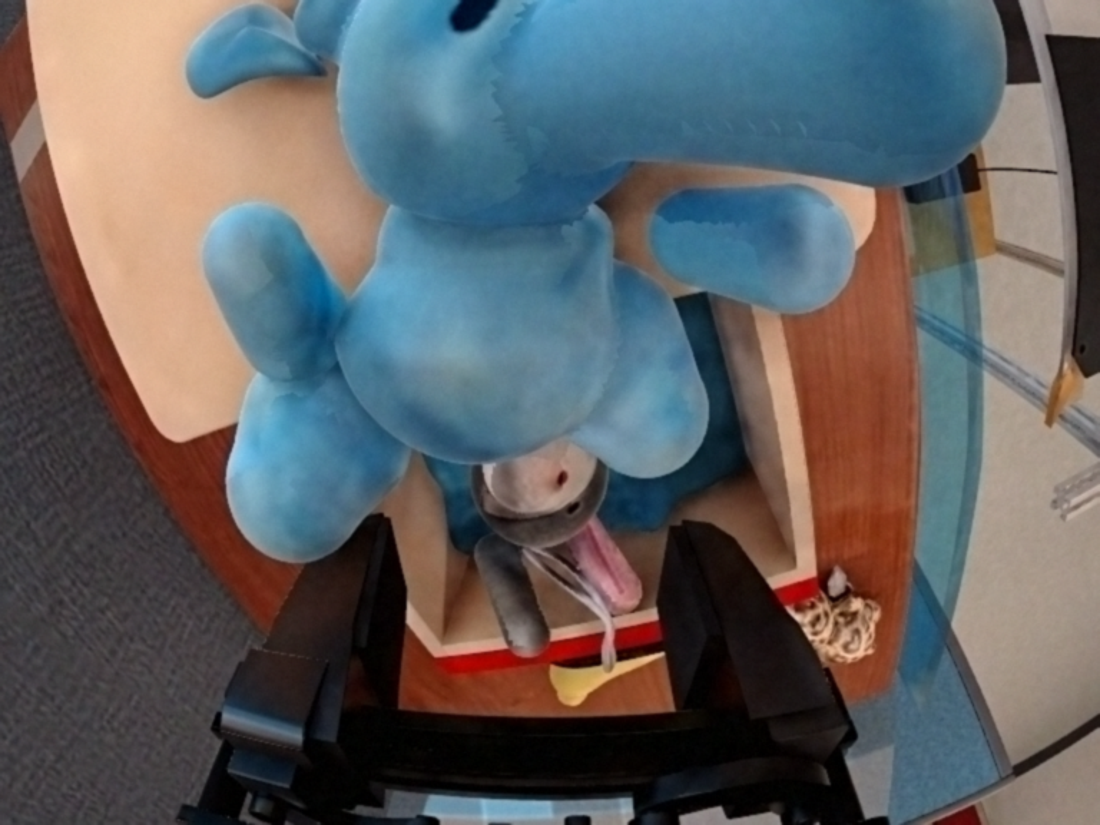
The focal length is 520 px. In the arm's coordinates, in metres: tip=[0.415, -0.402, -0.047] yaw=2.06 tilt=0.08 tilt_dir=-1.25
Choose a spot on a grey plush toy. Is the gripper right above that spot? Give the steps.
Grey plush toy: pixel (556, 480)
Spot straight below the gripper: (538, 528)
Offset right in the image ~ 0.004 m
Offset up in the image ~ 0.016 m
Image right, in the arm's axes = (cos(yaw), sin(yaw)) = (cos(2.06), sin(2.06)) = (-0.470, 0.883)
Image up, in the arm's axes = (-sin(yaw), cos(yaw)) = (-0.883, -0.470)
Move = offset right * image right + offset up * image up = 0.004 * (-0.470, 0.883) + 0.016 * (-0.883, -0.470) = (-0.016, -0.004) m
Goal = tip + move = (0.415, -0.402) + (-0.016, -0.004) = (0.399, -0.406) m
Length of the move = sqrt((-0.016)**2 + (-0.004)**2) = 0.016 m
Lined up (within 0.02 m)? 0.016 < 0.02, so yes
